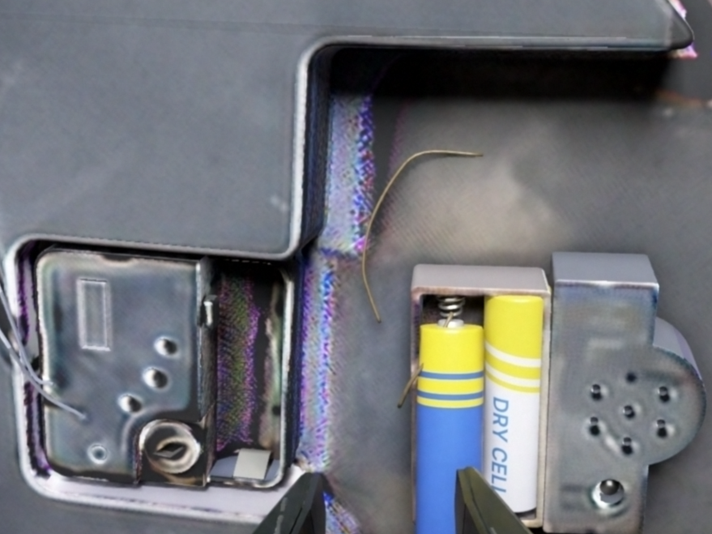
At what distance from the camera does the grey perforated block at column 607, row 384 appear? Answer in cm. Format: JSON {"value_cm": 18.4}
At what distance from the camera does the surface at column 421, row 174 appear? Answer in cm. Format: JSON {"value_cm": 19.2}
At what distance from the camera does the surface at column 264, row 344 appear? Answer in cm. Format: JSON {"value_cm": 20.7}
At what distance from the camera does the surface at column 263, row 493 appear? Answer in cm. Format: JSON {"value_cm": 20.8}
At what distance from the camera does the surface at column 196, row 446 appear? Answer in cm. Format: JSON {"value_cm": 20.1}
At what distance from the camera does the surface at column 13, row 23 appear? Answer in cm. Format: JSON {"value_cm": 17.4}
